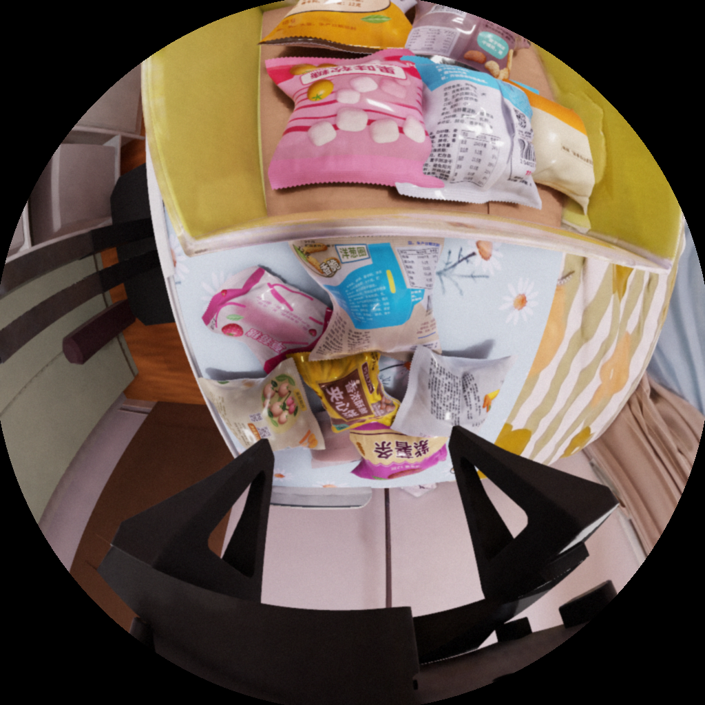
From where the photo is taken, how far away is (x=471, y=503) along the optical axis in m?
0.080

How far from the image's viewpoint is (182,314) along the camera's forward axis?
211 mm

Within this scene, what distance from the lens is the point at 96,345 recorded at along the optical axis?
0.665 meters

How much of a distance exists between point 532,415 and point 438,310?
2.057ft

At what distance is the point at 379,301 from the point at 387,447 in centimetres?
16.6

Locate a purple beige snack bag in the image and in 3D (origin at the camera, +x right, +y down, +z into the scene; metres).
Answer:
(382, 454), at (0.032, 0.109, 0.247)

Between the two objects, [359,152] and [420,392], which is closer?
[359,152]

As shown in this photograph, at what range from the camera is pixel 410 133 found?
3.79 inches

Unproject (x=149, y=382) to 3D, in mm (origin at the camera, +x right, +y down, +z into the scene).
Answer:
(-1291, 191, 1197)

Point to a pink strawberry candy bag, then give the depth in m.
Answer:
(251, 304), 0.181 m

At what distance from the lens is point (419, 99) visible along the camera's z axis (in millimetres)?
90

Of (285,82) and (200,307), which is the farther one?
(200,307)

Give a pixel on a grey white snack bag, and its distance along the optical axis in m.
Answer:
(445,398), 0.188 m

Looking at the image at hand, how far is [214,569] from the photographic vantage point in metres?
0.043

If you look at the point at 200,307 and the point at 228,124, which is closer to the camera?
the point at 228,124

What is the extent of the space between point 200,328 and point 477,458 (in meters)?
0.255

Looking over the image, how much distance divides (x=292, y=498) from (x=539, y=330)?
1.438ft

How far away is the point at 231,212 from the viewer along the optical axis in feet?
0.328

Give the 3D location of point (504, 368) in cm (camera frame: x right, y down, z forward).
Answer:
(13.8, 1.5, 19.4)

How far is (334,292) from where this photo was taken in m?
0.163
